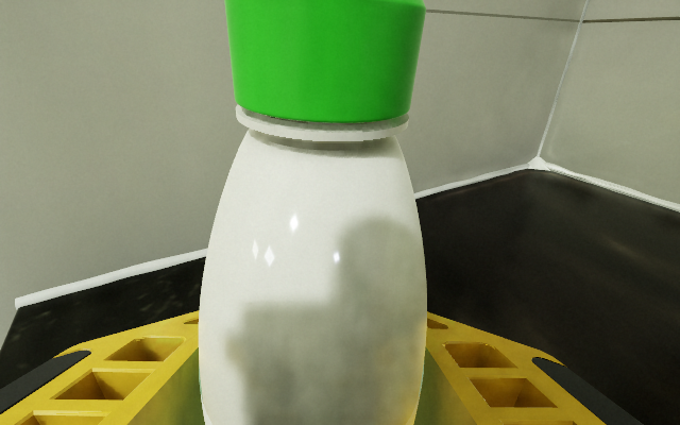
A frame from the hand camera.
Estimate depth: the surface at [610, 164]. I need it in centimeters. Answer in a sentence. I'd estimate 34.6 centimetres.
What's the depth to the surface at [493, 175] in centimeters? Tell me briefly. 37.4 centimetres.
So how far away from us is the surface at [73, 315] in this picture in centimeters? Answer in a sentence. Its depth is about 18.3 centimetres.
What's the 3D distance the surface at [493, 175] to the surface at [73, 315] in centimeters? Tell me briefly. 39.9 centimetres
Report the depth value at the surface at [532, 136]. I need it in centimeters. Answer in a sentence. The camera is 38.8 centimetres from the surface at [532, 136].
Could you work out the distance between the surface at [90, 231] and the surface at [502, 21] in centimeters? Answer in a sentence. It's about 36.1 centimetres.
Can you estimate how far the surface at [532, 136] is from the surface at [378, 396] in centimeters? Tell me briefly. Close to 43.1 centimetres.
